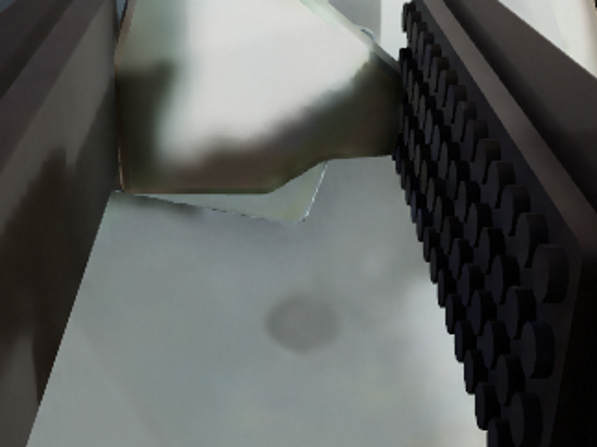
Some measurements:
lens-to-spot at pixel (335, 82) distance:
0.107 m
sensor-to-spot at pixel (37, 388) distance:
0.070 m
far object the spot at pixel (551, 398) vs the spot at pixel (156, 15):
the spot at pixel (156, 15)
the spot at pixel (246, 106) observed depth:
0.108 m
